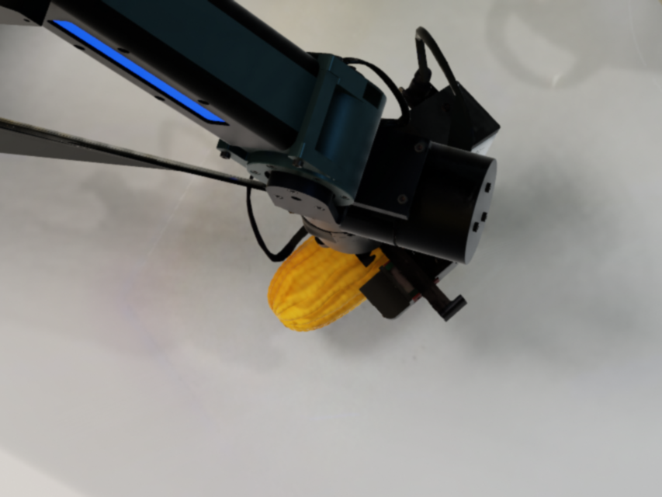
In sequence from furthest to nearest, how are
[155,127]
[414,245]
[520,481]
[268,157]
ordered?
1. [155,127]
2. [520,481]
3. [414,245]
4. [268,157]

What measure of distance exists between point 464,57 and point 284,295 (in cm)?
24.0

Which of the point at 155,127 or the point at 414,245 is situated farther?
the point at 155,127

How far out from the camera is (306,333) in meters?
1.383

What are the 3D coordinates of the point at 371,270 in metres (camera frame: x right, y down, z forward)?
(0.026, 0.014, 1.301)

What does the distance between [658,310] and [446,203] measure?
0.303 meters

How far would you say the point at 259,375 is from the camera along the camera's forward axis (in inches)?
54.27

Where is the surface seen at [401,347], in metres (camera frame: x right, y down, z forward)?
(0.047, 0.067, 1.374)

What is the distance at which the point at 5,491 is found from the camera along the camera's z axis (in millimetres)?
1375

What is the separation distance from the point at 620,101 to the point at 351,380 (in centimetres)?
26.8

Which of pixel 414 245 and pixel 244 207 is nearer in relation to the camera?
pixel 414 245

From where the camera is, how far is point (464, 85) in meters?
1.419

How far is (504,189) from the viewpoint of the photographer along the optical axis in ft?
4.580

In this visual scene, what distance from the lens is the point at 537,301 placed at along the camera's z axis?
54.03 inches

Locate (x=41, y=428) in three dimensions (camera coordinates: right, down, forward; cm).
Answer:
(-19.6, 12.2, 138.4)

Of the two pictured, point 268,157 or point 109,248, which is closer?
point 268,157

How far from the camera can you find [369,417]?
1.363 meters

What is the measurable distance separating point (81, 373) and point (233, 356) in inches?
4.11

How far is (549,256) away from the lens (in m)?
1.380

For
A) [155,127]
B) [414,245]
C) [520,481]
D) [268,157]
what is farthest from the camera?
[155,127]

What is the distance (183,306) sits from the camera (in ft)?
4.584

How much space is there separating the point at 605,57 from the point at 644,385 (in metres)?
0.232

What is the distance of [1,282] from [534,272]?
1.204 ft
